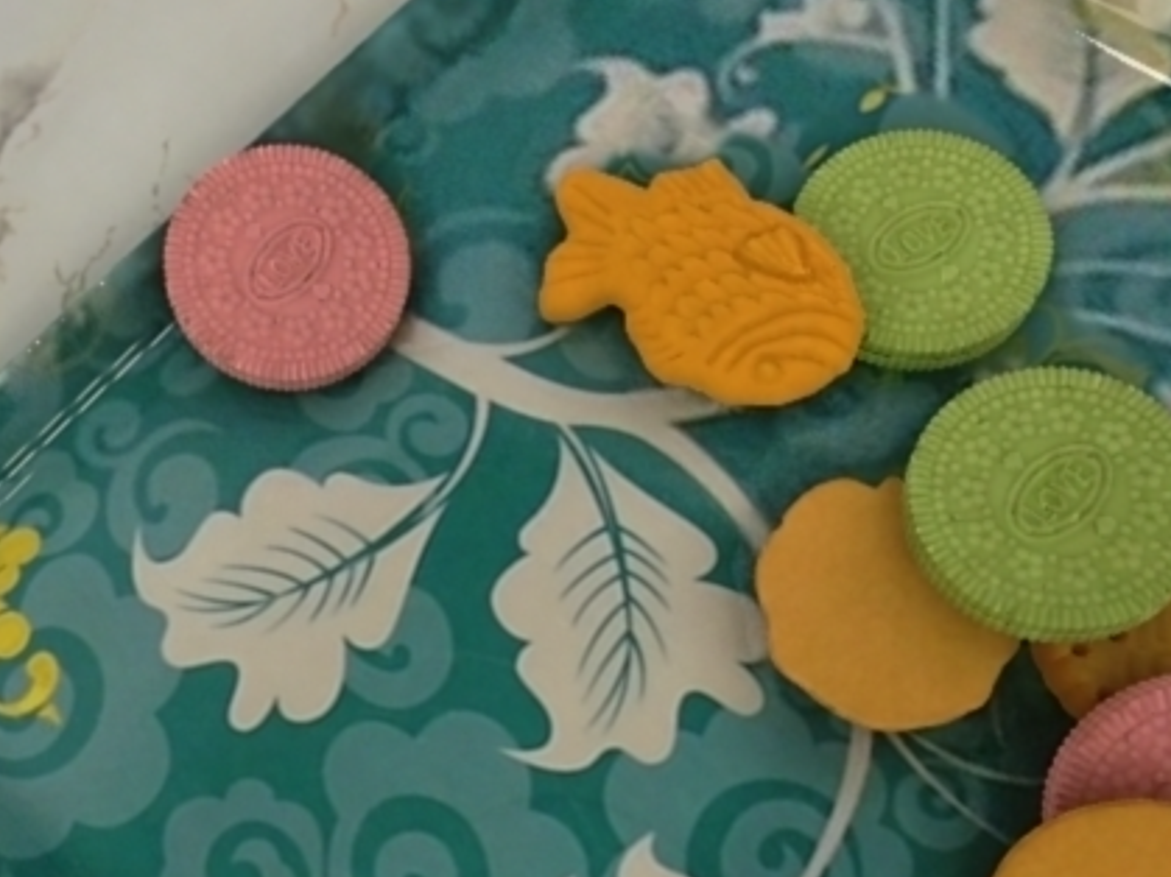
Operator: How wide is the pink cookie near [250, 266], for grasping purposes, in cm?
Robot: 4.4 centimeters
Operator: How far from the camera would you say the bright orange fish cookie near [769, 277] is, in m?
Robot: 0.227 meters
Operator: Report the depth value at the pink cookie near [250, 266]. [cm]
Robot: 24.4 centimeters
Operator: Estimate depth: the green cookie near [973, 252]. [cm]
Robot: 23.5 centimeters
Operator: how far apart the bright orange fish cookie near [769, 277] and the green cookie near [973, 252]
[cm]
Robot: 3.9 centimeters
